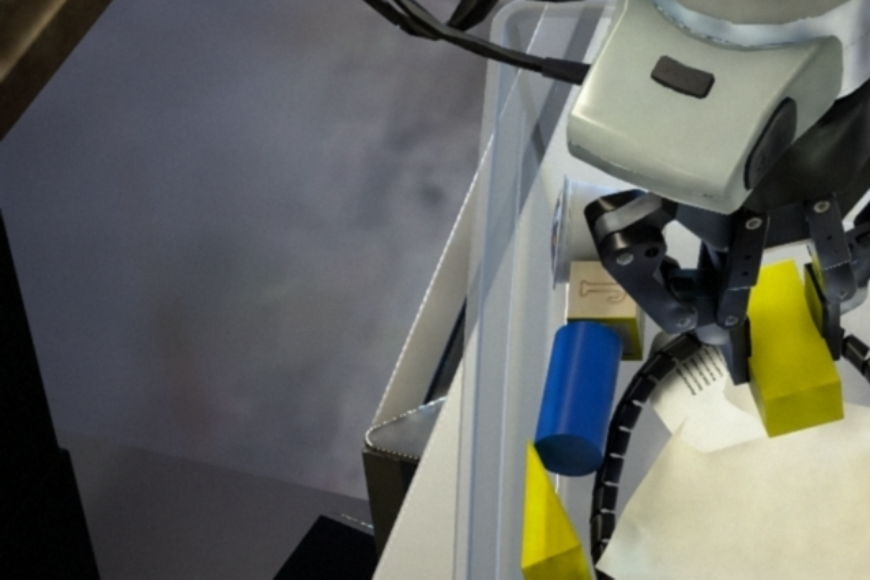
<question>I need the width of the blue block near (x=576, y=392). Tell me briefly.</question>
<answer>Around 3 cm, I'd say.</answer>
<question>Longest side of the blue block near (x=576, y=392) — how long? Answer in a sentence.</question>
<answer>It's 7 cm long.</answer>
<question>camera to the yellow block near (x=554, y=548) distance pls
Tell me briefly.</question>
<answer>Estimated at 157 cm.</answer>
